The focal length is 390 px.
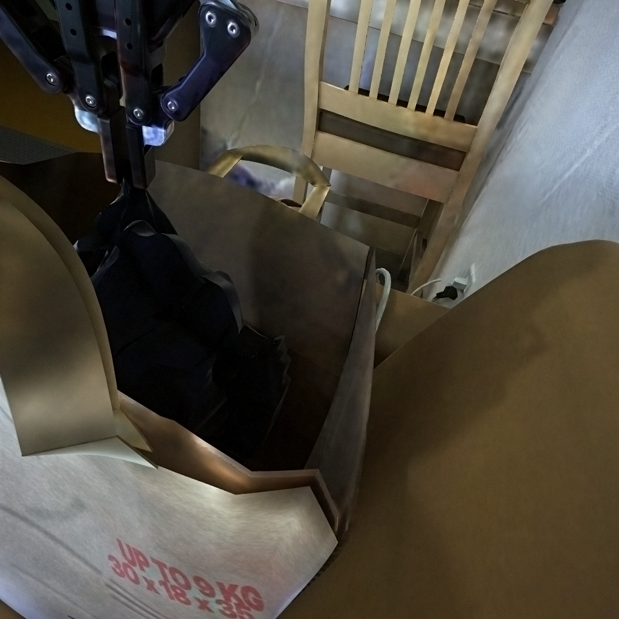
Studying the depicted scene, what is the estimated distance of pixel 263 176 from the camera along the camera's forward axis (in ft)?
5.943

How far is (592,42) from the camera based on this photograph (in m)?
0.654

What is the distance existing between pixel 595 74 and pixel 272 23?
1.224m

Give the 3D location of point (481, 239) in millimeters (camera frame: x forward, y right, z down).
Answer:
(916, 404, -166)

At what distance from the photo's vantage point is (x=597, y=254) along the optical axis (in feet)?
0.814

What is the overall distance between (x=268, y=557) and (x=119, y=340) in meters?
0.139

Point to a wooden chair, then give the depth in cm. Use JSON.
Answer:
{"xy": [451, 155], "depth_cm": 100.7}

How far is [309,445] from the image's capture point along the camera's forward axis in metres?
0.399

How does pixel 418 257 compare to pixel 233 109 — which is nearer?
pixel 418 257

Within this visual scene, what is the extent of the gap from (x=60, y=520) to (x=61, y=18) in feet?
0.894

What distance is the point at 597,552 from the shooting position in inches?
5.03

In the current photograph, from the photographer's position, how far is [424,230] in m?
1.554

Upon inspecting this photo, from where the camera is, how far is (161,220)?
0.262 m

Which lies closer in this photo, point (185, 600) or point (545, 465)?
point (545, 465)

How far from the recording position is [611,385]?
0.170 m

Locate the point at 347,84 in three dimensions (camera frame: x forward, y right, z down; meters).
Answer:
(1.488, 0.147, -0.860)

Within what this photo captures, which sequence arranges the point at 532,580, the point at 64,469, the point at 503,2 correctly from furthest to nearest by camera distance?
1. the point at 503,2
2. the point at 64,469
3. the point at 532,580

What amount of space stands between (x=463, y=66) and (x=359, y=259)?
0.774 metres
